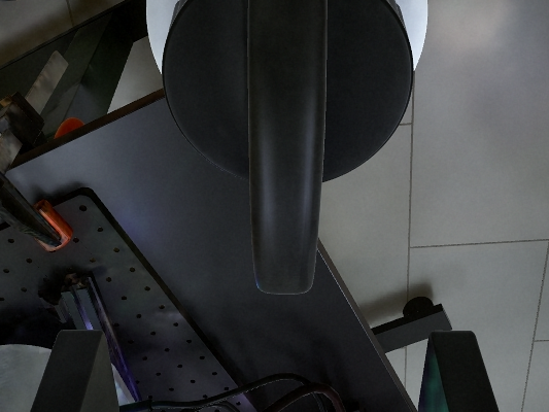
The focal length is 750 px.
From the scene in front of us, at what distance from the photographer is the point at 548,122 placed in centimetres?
143.5

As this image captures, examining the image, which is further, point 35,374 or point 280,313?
point 280,313

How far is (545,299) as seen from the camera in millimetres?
1692

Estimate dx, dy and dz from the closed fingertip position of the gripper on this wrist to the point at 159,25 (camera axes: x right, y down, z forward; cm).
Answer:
(-3.4, -8.1, 9.6)

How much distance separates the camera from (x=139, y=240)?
678mm

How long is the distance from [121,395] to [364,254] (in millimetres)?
986

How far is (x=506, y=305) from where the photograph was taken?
1.705 meters

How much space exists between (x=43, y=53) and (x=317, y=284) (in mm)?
783

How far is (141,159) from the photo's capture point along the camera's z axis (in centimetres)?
63.0

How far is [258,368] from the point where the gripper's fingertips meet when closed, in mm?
657

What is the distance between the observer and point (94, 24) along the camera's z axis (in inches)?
47.79

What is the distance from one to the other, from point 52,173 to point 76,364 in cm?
55.2

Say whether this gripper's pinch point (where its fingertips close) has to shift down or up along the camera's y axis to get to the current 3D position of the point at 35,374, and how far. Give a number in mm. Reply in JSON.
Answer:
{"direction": "down", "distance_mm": 122}

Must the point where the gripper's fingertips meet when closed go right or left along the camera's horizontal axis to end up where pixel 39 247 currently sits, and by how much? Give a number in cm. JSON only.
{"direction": "left", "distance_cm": 20.8}

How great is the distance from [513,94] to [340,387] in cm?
83.0

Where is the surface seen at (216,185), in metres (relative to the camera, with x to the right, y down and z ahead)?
(-0.050, -0.017, 0.645)

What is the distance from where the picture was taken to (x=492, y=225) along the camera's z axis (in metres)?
1.576

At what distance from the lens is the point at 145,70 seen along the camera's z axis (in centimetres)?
138.8

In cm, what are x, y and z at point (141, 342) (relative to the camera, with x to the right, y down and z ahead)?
(-13.0, 13.4, 73.2)

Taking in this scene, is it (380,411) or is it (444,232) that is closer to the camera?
(380,411)

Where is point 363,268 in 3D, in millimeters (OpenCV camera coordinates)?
(196, 138, 1649)

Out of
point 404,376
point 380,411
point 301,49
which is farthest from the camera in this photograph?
point 404,376

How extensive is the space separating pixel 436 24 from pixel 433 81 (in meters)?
0.113

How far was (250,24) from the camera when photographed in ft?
0.496

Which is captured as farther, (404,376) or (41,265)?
(404,376)

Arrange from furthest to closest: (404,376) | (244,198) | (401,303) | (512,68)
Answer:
1. (404,376)
2. (401,303)
3. (512,68)
4. (244,198)

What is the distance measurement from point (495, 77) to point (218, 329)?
2.871 ft
